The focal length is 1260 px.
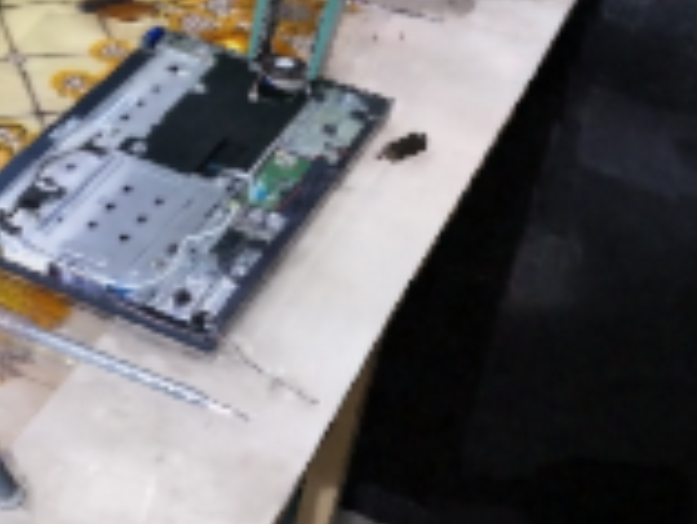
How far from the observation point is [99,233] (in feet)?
2.235

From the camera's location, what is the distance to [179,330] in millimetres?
637

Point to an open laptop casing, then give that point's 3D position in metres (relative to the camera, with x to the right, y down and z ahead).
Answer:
(108, 193), at (-0.138, -0.040, 0.711)

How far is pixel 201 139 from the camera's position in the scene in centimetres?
76.9

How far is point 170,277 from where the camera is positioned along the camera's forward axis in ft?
2.186
